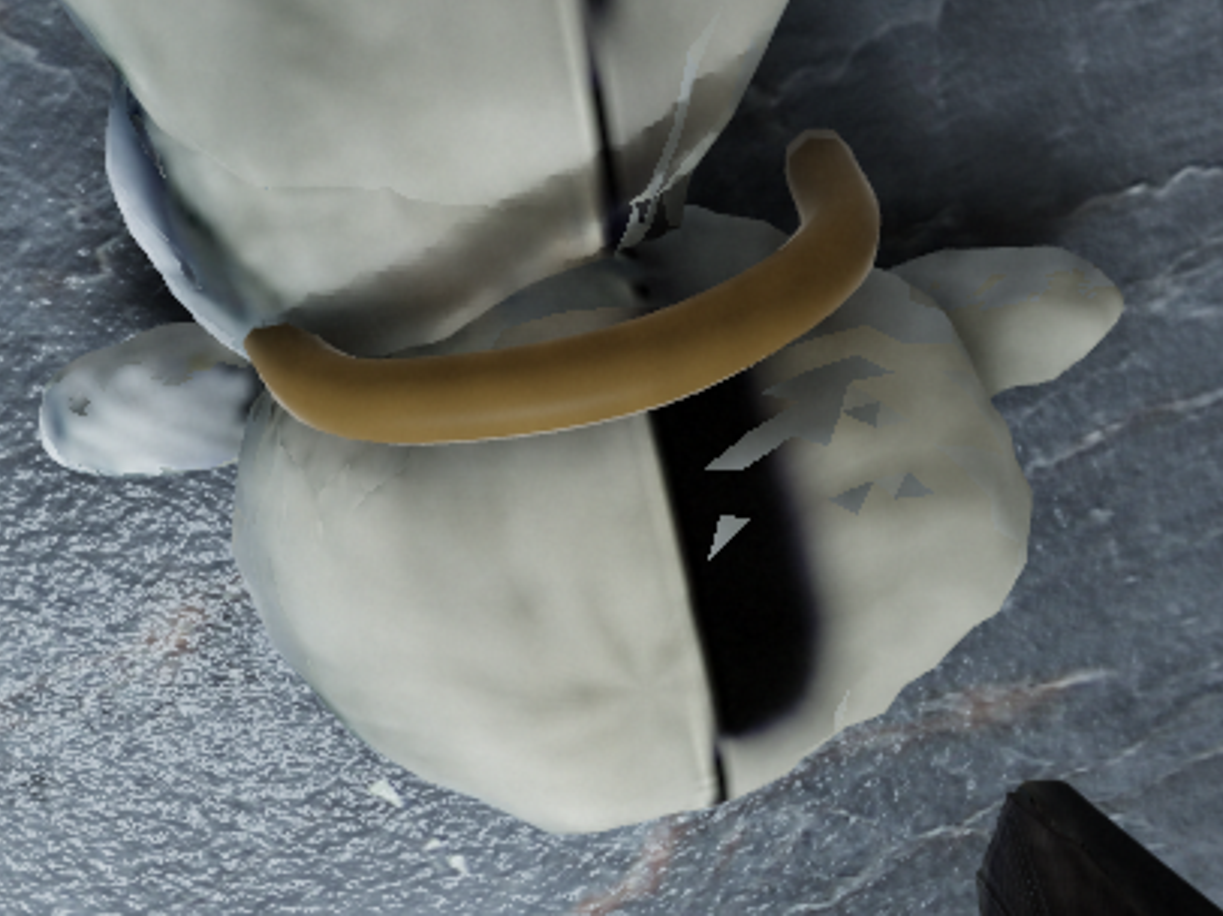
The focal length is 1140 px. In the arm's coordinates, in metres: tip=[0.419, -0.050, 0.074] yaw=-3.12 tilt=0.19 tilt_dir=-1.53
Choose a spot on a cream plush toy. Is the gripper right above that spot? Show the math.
Cream plush toy: pixel (447, 465)
Going straight down, the gripper lands at: (469, 570)
Gap right in the image ≈ -0.003 m
Gap up in the image ≈ 0.011 m
Image right, in the arm's axes = (cos(yaw), sin(yaw)) = (cos(-3.12), sin(-3.12)) = (-1.000, -0.022)
Image up, in the arm's axes = (-sin(yaw), cos(yaw)) = (0.022, -1.000)
Move = gap right × image right + gap up × image up = -0.003 × (-1.000, -0.022) + 0.011 × (0.022, -1.000) = (0.003, -0.011) m
New position = tip + move = (0.419, -0.050) + (0.003, -0.011) = (0.422, -0.061) m
Distance to move = √(0.003² + (-0.011)²) = 0.011 m
Lined up (within 0.02 m)? 0.011 < 0.02, so yes
